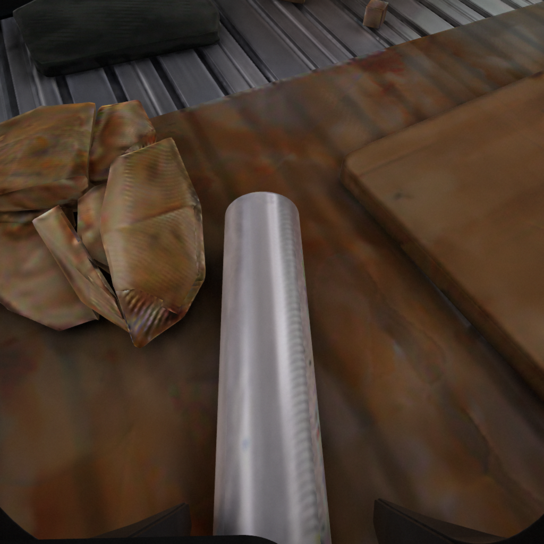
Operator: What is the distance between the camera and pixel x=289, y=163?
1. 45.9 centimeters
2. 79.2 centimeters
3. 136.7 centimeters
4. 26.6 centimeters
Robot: 4. 26.6 centimeters
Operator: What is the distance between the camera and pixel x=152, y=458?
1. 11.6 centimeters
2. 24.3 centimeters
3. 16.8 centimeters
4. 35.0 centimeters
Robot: 3. 16.8 centimeters
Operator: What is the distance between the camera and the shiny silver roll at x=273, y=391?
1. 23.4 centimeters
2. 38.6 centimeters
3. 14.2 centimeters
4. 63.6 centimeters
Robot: 3. 14.2 centimeters
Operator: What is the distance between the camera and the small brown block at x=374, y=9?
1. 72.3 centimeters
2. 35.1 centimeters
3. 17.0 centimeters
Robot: 2. 35.1 centimeters
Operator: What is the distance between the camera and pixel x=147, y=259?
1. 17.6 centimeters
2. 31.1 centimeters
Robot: 1. 17.6 centimeters
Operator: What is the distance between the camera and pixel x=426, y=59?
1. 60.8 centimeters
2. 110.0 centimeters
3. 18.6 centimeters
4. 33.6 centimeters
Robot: 4. 33.6 centimeters
